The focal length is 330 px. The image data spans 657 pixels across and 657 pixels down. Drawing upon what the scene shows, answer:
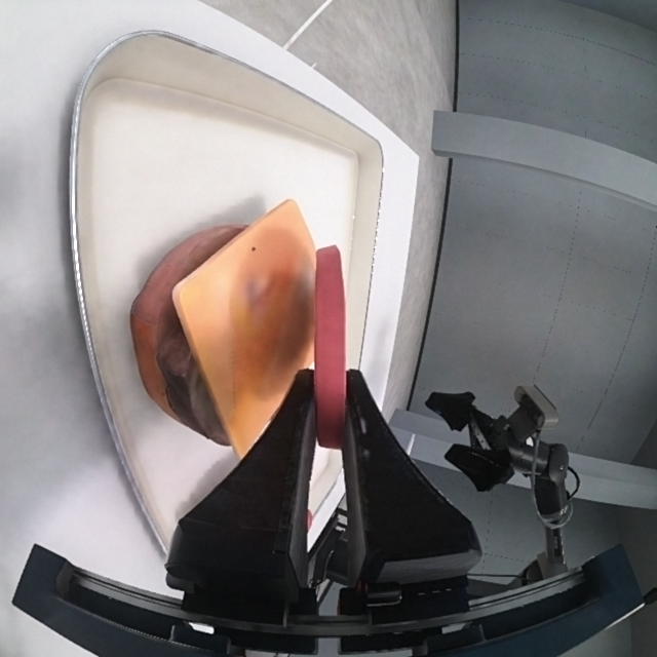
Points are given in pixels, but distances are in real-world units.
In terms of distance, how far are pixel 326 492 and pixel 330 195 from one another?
0.310m

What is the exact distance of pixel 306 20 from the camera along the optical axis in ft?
3.744

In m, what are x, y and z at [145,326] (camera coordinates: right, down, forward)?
(-0.063, -0.001, 0.103)

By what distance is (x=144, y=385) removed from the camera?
0.384 feet

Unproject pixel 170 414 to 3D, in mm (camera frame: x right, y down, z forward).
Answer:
(-65, 36, 125)

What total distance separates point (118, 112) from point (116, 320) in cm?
7.3

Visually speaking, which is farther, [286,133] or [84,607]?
[286,133]

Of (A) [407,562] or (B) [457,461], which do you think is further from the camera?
(B) [457,461]

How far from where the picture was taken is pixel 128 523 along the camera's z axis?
0.397 ft

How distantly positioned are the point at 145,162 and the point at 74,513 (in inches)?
5.47

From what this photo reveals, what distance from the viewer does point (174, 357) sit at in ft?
0.325

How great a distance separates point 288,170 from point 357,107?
0.128m

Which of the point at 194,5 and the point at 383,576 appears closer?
the point at 383,576

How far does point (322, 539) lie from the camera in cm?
50.9

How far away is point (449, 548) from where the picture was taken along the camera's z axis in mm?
42

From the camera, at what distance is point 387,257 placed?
1.445ft

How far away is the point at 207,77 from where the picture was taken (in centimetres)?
9.1

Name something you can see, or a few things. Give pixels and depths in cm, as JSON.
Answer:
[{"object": "red tomato slice", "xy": [326, 396], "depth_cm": 9.1}, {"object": "dark brown meat patty", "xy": [179, 378], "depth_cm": 9.9}]
